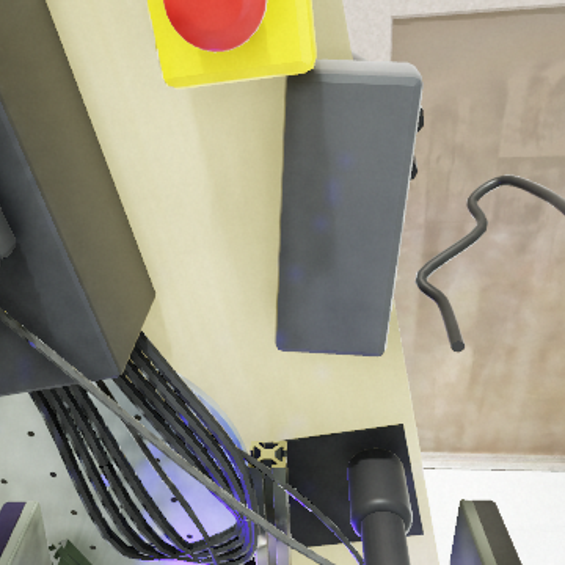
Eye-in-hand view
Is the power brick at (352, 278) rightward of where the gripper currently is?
Yes.
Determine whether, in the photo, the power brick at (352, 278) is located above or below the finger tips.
Above.
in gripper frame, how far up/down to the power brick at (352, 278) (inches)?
Down 1.6 inches.
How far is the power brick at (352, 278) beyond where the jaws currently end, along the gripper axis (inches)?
7.8 inches.
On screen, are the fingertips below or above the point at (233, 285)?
Below.
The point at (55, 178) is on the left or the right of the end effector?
Left.
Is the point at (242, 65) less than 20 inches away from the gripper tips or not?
Yes.
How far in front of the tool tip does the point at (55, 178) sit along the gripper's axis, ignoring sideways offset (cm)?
17.0 centimetres.
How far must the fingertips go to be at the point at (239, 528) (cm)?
31.2 centimetres.
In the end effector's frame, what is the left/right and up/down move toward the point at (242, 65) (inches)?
Left 0.3 inches and up 2.8 inches.
